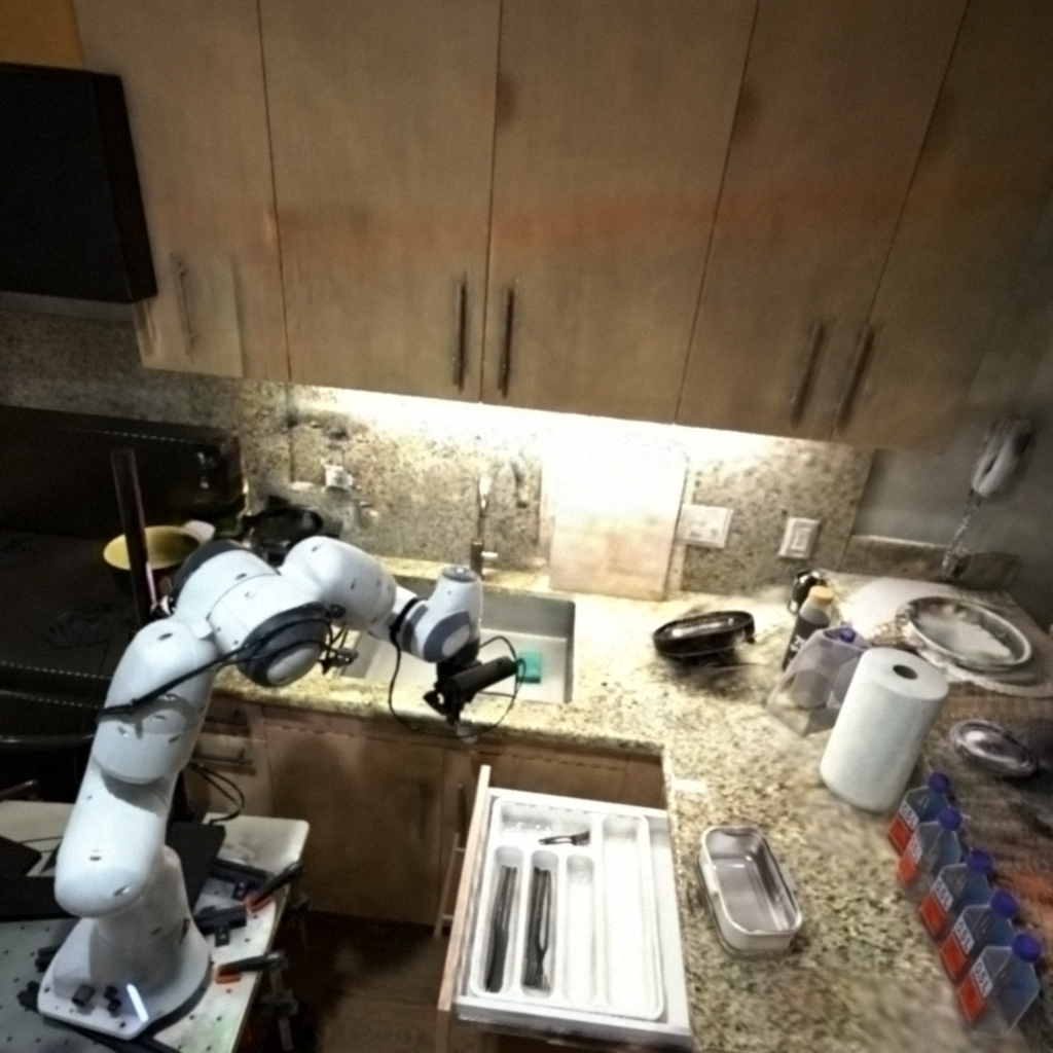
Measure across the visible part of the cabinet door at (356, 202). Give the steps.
True span ~ 40.2 cm
Edge pixels: (276, 202), (491, 202)
Span in pixels = 491 - 276 = 215 px
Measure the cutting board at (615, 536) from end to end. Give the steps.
True span ~ 41.6 cm
Edge pixels: (608, 595), (626, 445)
Span in pixels = sqrt((626 - 608)**2 + (595 - 445)**2) = 151 px
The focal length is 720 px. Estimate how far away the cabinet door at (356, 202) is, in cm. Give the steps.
Depth = focal length * true span / span in pixels = 720 * 40.2 / 215 = 134.6 cm
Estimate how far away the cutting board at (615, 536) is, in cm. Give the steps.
Depth = focal length * true span / span in pixels = 720 * 41.6 / 151 = 198.4 cm
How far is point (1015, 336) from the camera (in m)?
1.655
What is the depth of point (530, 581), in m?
2.001
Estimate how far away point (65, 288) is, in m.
1.355
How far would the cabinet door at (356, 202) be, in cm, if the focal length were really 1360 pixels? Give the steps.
Depth = focal length * true span / span in pixels = 1360 * 40.2 / 215 = 254.3 cm
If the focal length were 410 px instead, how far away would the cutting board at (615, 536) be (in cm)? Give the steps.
Depth = focal length * true span / span in pixels = 410 * 41.6 / 151 = 113.0 cm
